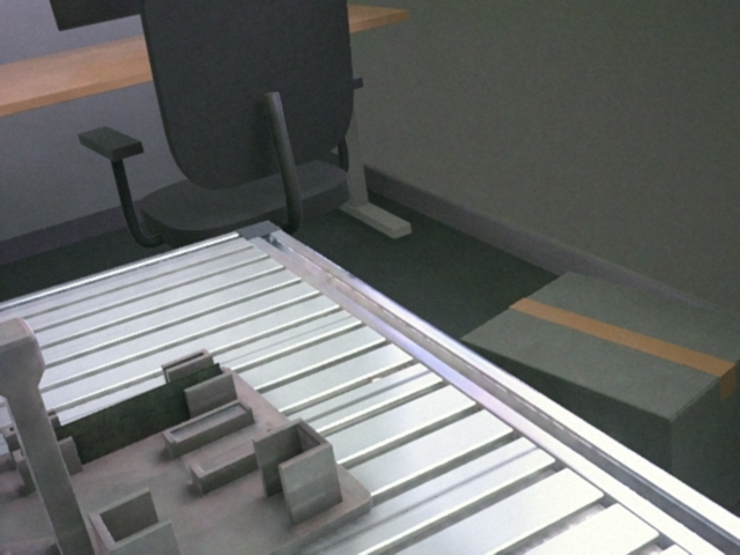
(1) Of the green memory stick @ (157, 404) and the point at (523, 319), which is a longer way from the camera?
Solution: the point at (523, 319)
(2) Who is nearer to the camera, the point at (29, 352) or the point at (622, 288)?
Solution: the point at (29, 352)
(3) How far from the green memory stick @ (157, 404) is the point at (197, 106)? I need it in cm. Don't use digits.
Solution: one hundred thirty-three centimetres
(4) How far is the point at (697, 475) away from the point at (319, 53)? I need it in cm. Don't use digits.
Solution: one hundred sixteen centimetres
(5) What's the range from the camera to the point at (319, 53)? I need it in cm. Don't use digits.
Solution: one hundred ninety-two centimetres
